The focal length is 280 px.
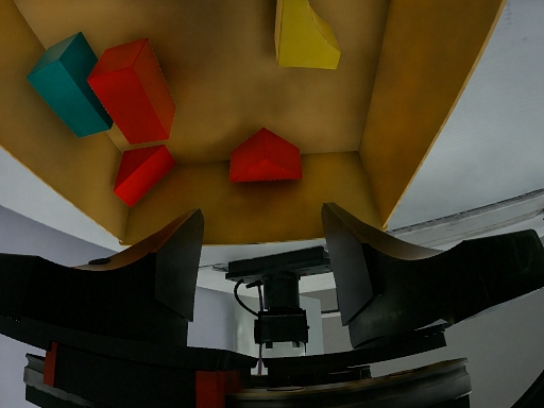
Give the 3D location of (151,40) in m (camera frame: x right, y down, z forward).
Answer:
(-0.058, -0.078, 0.109)

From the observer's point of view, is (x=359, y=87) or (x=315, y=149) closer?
(x=359, y=87)

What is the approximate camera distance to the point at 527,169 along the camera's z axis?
0.735 ft

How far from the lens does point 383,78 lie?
0.414ft

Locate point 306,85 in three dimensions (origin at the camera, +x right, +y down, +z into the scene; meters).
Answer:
(0.019, -0.065, 0.143)

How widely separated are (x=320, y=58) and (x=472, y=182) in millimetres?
254

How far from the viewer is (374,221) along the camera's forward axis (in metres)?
0.17

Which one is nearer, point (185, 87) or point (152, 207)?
point (185, 87)

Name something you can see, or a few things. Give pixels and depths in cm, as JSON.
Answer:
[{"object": "red rectangular block", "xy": [138, 117], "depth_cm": 12.1}, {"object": "red triangular block", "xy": [273, 160], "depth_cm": 16.6}, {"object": "yellow arch block", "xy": [303, 38], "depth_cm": 9.0}]

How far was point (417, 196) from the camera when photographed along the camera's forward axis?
0.28 m

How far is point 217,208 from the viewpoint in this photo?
7.29 inches

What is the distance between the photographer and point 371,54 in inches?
4.81

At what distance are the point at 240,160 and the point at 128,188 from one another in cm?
8.2

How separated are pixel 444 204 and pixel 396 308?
29.3cm

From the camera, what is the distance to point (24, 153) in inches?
3.59

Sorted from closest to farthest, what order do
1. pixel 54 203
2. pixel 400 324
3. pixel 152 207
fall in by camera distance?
1. pixel 400 324
2. pixel 152 207
3. pixel 54 203

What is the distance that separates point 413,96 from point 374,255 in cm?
6.9

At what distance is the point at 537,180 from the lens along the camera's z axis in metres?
0.25
